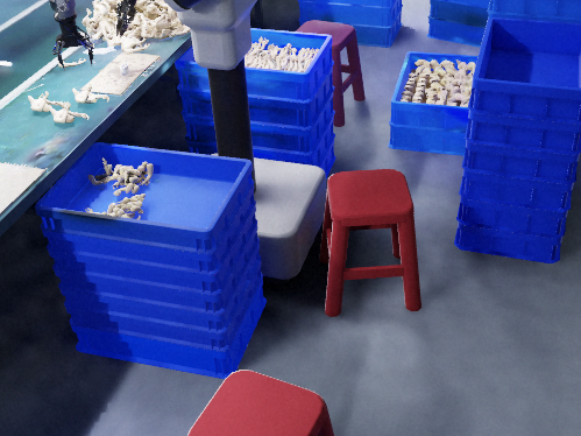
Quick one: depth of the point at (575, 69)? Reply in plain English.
Relative to the camera, the point at (575, 69) sits at a depth of 9.1 feet.

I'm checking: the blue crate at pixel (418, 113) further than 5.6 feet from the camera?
yes

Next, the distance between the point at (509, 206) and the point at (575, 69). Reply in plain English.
A straight line from the point at (509, 206) to the point at (575, 69) would be 1.9 feet long.

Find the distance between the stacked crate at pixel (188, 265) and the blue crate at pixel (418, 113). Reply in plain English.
As the crow flies, the stacked crate at pixel (188, 265) to the blue crate at pixel (418, 113) is 5.3 feet.

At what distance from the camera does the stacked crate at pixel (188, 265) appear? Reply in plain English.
As far as I can tell, the stacked crate at pixel (188, 265) is 7.3 feet from the camera.

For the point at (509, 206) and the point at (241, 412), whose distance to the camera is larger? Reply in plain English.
Of the point at (509, 206) and the point at (241, 412), the more remote from the camera is the point at (509, 206).

